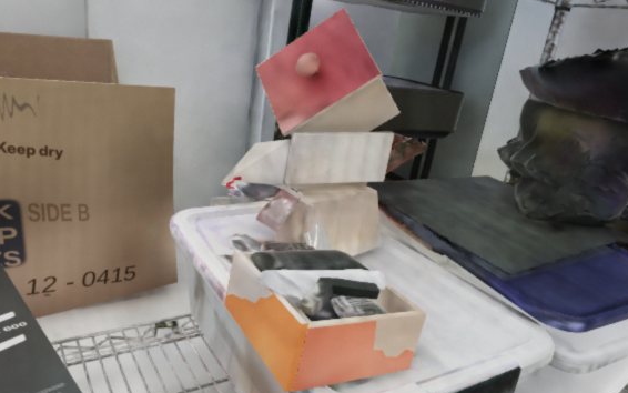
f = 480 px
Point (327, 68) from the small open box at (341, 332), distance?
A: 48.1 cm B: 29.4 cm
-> B: 29.4 cm
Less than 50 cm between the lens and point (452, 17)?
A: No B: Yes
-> A: No
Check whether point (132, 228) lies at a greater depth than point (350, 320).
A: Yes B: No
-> A: Yes
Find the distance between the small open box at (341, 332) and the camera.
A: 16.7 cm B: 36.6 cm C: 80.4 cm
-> B: 36.6 cm
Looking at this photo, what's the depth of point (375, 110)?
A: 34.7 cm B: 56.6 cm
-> B: 56.6 cm
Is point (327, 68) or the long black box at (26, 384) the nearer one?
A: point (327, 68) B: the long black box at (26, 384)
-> B: the long black box at (26, 384)
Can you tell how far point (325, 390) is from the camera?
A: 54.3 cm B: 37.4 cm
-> B: 37.4 cm
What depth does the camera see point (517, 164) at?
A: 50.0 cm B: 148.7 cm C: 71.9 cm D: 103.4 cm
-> C: 71.9 cm
